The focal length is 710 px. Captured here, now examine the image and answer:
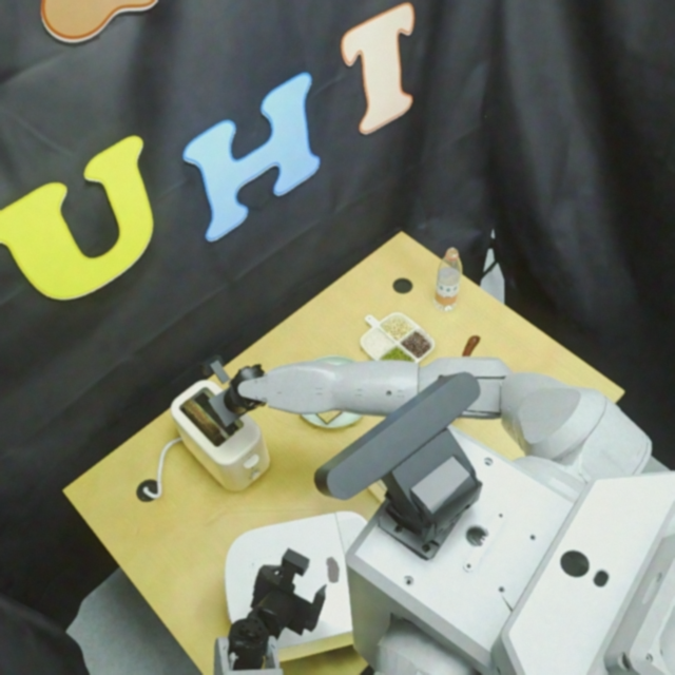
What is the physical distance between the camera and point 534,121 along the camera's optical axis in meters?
2.031

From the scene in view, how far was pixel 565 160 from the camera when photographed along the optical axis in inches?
79.54

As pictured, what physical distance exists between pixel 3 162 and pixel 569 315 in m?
1.798

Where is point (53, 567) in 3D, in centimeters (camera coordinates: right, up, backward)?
(-82.1, -66.6, -204.5)

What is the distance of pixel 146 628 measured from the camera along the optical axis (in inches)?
87.75

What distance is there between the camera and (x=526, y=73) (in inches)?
77.17

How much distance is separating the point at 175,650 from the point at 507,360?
4.434 ft

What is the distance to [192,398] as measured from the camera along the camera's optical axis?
5.458 feet

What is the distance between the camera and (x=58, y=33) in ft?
3.768

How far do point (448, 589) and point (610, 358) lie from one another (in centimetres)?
188.4

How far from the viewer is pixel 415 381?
4.119 ft

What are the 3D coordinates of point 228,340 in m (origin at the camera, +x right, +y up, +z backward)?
(-0.306, -0.007, -1.982)

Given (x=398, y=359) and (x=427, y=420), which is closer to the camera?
(x=427, y=420)

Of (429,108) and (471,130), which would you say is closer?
(429,108)

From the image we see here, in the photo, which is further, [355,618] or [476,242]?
[476,242]

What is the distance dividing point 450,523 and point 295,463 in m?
1.095

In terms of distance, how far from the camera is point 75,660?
194.5 cm
